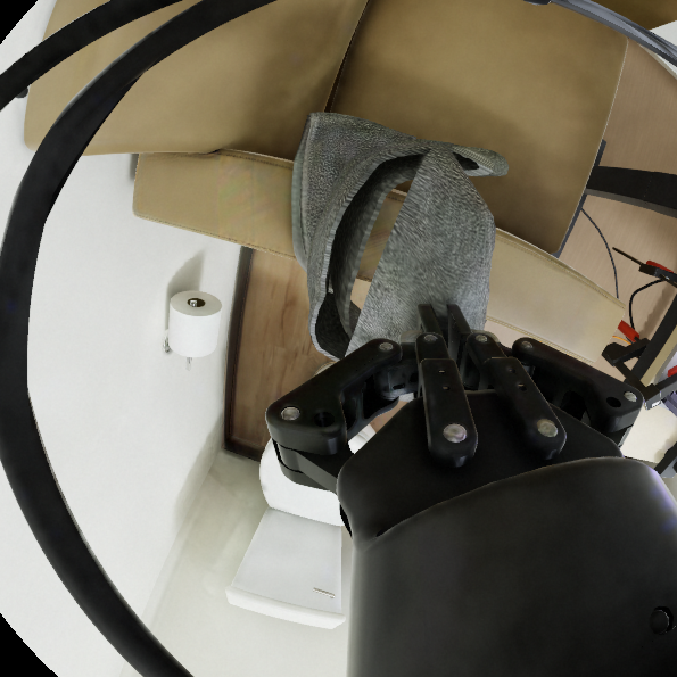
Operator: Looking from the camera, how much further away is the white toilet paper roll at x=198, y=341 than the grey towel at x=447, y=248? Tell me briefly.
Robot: 0.49 metres farther.
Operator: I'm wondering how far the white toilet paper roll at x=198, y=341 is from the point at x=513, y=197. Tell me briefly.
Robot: The distance is about 0.68 metres.
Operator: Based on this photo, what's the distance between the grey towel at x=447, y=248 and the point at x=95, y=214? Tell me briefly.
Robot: Close to 0.48 metres.
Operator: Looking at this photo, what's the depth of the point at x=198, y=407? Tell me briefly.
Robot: The depth is 1.06 metres.
